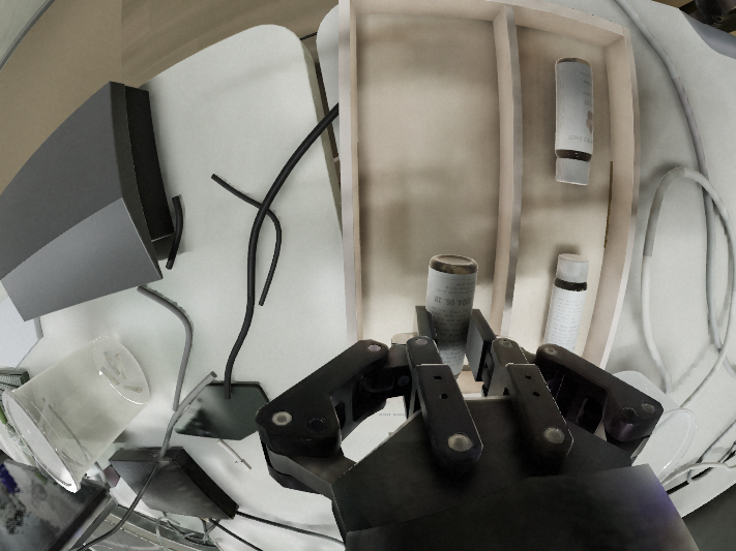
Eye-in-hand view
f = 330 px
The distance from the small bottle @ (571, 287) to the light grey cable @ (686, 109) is 7.2 inches.
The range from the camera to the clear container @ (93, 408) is 7.7 inches.
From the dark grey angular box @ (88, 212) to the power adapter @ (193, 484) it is 12.3 inches.
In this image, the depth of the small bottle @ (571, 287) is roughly 6.8 inches.
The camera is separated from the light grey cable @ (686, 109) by 5.5 inches.
